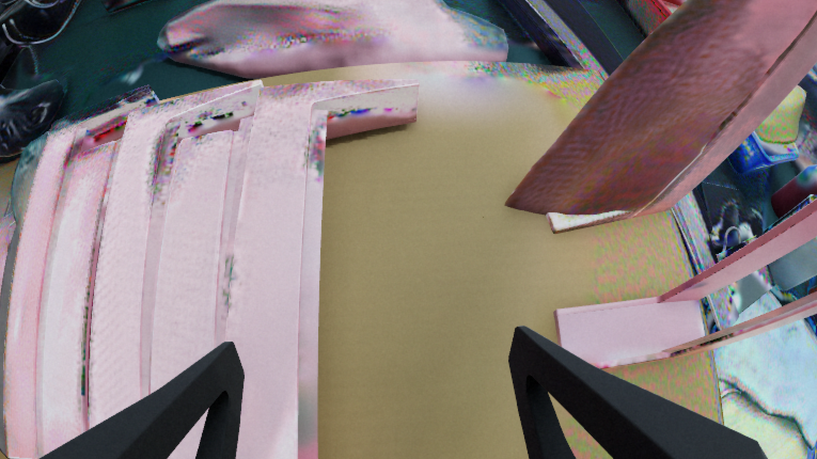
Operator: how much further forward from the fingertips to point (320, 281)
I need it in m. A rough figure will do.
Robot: 0.12 m
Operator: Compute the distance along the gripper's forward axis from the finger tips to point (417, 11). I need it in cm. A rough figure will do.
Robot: 40 cm
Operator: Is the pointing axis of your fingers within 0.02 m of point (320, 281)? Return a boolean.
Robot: false
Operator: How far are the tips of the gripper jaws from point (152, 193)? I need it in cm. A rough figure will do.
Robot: 19 cm
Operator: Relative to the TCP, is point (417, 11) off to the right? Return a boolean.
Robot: true
